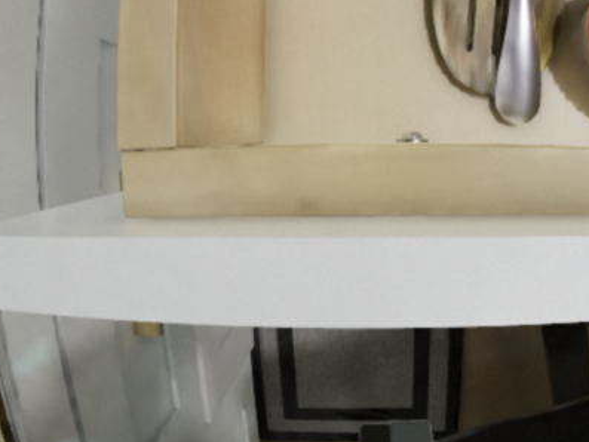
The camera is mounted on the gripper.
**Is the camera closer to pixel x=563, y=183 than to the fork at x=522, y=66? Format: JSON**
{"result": true}

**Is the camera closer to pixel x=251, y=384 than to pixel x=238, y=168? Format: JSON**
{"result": false}

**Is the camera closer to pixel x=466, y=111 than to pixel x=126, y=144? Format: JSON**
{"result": false}

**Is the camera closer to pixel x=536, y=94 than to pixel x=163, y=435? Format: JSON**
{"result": true}

